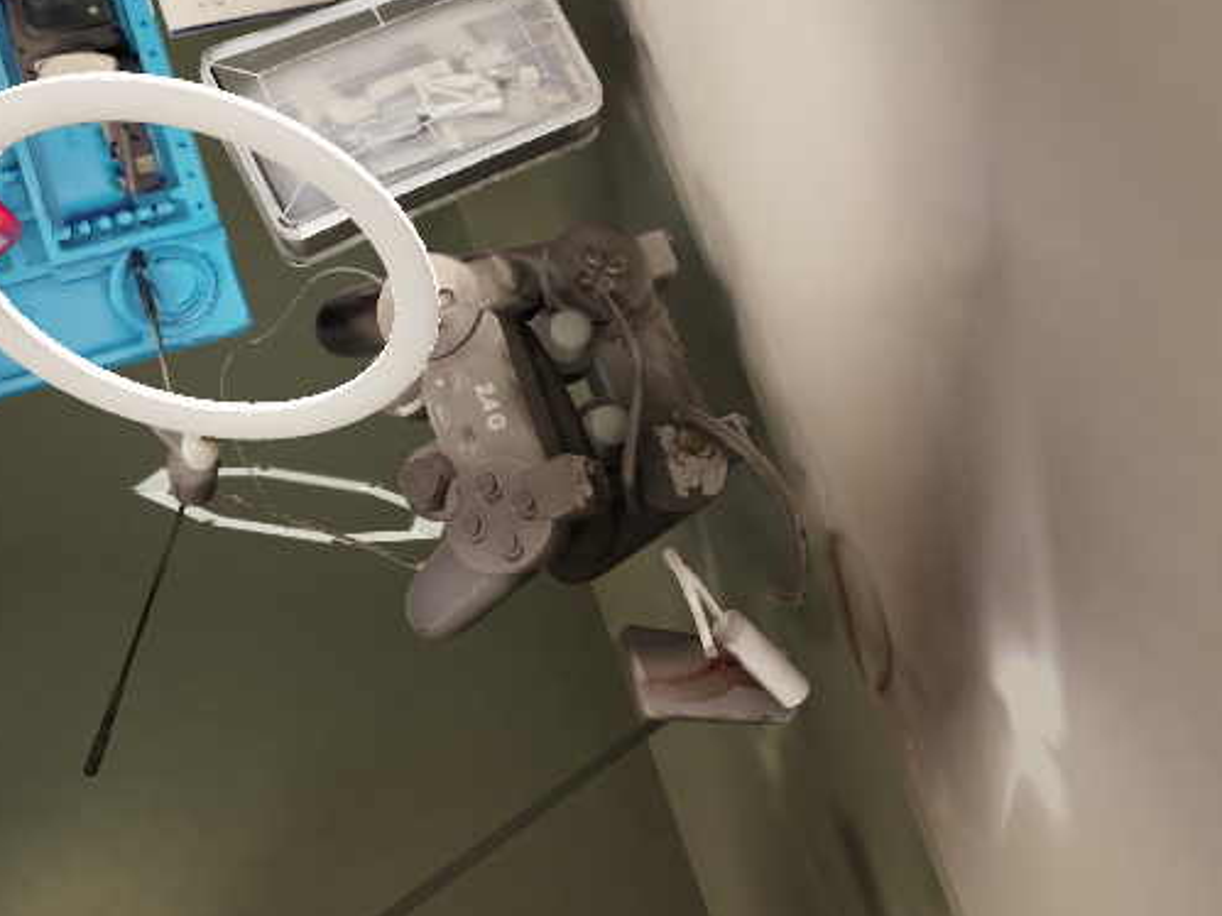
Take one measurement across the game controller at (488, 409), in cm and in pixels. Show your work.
Real span ≈ 13.4 cm
Opposite edges: (467, 262), (514, 592)
Span in the image = sqrt((514 - 467)^2 + (592 - 262)^2) = 333 px
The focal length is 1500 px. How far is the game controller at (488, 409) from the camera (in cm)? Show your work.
Distance = focal length * real span / span in the image = 1500 * 13.4 / 333 = 60.4 cm
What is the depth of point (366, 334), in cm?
62.4
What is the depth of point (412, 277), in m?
0.463
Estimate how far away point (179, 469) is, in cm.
54.7
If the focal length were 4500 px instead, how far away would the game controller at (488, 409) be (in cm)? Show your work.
Distance = focal length * real span / span in the image = 4500 * 13.4 / 333 = 181.1 cm
